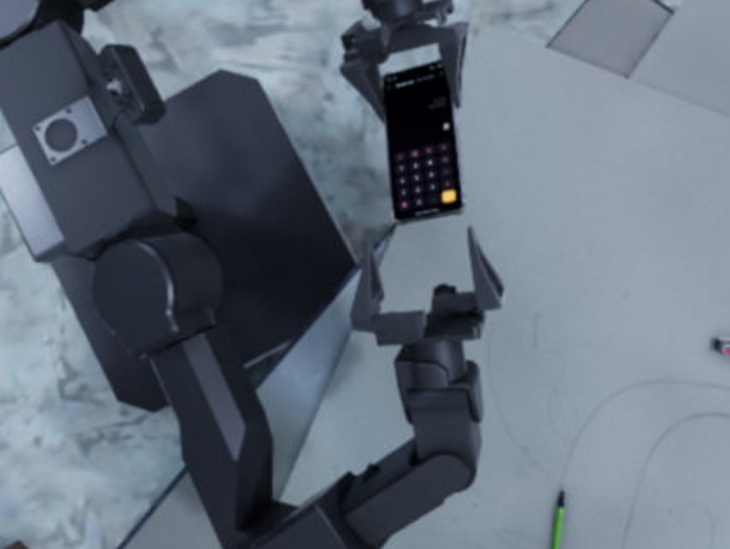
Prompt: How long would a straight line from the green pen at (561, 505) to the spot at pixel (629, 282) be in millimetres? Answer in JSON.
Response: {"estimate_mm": 330}

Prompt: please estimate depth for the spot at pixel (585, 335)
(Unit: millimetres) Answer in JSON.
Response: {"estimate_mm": 1069}

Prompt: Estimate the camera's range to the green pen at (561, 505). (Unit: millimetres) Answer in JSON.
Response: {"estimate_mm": 1052}

